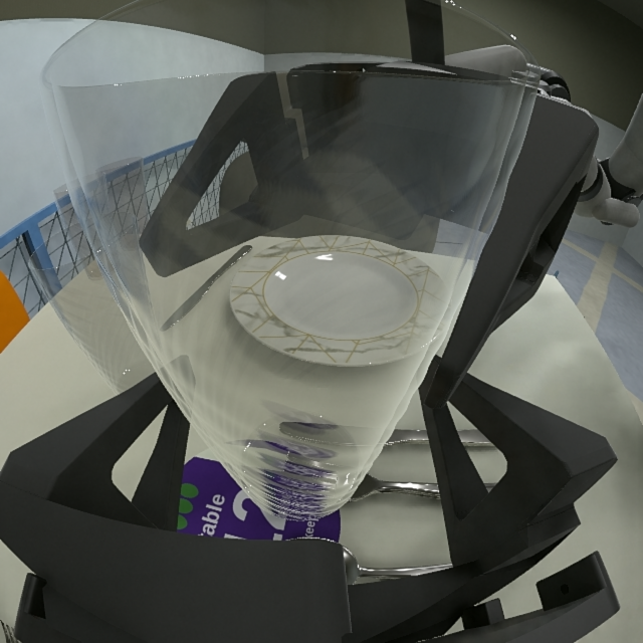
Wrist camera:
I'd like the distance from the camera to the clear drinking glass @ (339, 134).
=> 20 mm.
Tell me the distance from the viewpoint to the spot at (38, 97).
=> 587 mm.
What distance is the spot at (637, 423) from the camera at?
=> 217 mm.
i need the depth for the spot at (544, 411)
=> 64 mm.
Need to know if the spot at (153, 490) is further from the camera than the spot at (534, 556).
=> Yes.
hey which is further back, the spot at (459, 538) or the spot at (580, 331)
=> The spot at (580, 331).
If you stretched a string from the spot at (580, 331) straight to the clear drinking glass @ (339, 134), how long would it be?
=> 478 mm.
